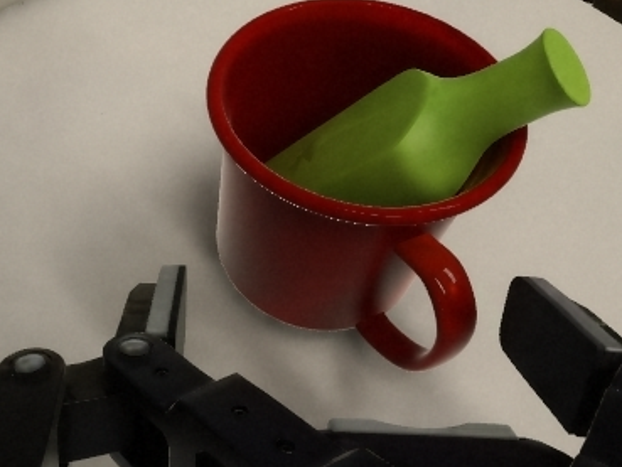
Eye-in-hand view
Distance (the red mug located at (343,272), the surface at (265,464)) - 0.11 meters
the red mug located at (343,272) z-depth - 0.18 meters
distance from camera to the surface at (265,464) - 0.08 meters
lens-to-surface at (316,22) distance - 0.20 meters
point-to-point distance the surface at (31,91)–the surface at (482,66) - 0.20 meters
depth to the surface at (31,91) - 0.27 meters
